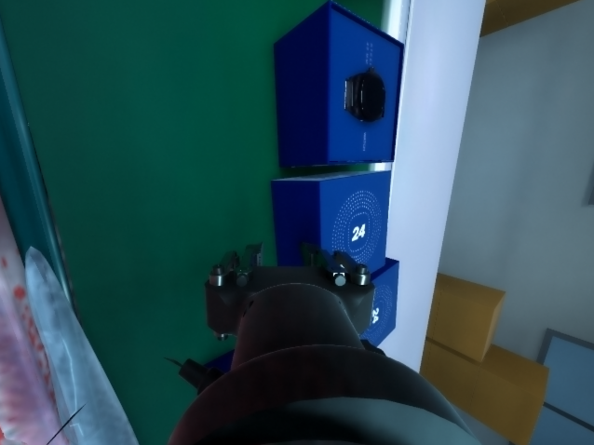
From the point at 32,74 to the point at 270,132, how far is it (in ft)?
0.59

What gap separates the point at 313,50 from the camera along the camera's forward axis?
20.1 centimetres

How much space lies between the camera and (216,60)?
0.20 meters

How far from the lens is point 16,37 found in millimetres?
123

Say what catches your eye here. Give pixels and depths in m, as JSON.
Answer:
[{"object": "blue box", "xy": [341, 47], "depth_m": 0.203}, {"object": "watch", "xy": [358, 87], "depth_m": 0.217}]

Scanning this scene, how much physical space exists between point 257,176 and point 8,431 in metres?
0.27

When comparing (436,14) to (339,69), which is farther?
(436,14)

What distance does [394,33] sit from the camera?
1.182ft

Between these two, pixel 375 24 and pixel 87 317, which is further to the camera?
pixel 375 24

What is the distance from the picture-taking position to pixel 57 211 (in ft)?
0.47

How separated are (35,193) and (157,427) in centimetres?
24.5

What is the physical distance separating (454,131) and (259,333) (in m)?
0.72

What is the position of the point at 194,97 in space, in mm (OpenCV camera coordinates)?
(-91, -108, 193)

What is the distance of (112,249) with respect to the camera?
0.17 metres

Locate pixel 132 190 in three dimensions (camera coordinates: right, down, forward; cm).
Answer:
(-13.4, -2.5, 17.0)

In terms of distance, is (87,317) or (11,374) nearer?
(11,374)

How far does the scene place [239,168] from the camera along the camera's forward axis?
231mm

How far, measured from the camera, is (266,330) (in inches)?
2.61
